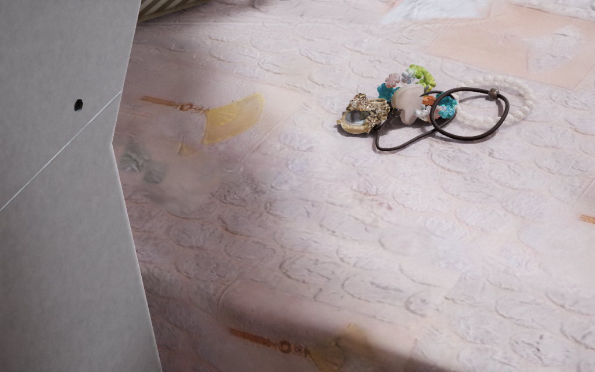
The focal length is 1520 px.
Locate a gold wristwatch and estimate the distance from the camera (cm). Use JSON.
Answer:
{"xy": [363, 114], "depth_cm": 117.2}

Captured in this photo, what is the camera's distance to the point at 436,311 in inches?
39.64

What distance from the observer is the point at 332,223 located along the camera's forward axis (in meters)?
1.087

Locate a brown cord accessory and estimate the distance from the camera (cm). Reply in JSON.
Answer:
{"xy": [404, 98], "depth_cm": 115.5}

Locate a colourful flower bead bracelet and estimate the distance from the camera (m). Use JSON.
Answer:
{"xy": [411, 72], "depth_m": 1.177}

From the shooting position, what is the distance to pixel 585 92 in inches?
46.44

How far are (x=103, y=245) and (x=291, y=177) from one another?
0.279 m

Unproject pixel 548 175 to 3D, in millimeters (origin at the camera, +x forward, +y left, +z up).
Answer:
(1105, -183, 8)

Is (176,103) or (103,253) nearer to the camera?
(103,253)

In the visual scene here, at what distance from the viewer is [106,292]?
0.892 m

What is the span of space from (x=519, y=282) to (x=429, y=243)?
7.3 centimetres

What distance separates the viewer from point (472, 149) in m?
1.139

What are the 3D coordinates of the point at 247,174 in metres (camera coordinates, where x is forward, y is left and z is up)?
(1.141, 0.037, 0.009)

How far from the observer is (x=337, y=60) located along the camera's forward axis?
4.099ft

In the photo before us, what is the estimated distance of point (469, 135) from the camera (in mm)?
1152

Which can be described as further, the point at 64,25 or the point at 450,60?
the point at 450,60

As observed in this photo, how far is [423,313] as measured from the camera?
100.7 cm

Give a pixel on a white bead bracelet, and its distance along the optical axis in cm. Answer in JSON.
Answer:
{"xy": [530, 100], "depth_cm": 116.8}

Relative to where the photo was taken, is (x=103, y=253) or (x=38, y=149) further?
(x=103, y=253)

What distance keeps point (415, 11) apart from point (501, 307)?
0.373 meters

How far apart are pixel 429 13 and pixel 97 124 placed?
0.514 metres
